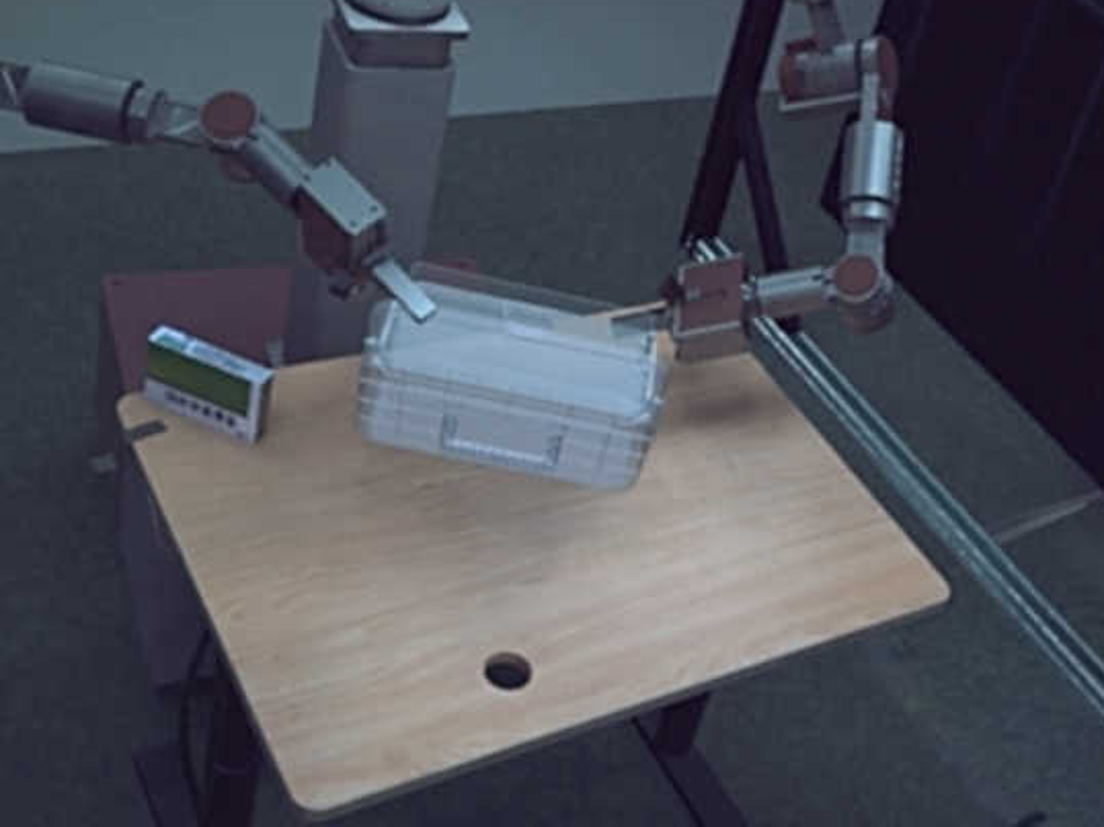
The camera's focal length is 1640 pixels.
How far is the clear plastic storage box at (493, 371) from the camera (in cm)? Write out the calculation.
True span ≈ 30.6 cm
Opposite edges: (365, 346), (662, 405)
Span in pixels = √((662 − 365)² + (405 − 346)²) = 303 px
Distance = focal length × true span / span in pixels = 1640 × 30.6 / 303 = 165.6 cm
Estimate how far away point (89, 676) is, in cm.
225.0
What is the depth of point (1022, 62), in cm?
322.0
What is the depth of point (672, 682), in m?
1.712
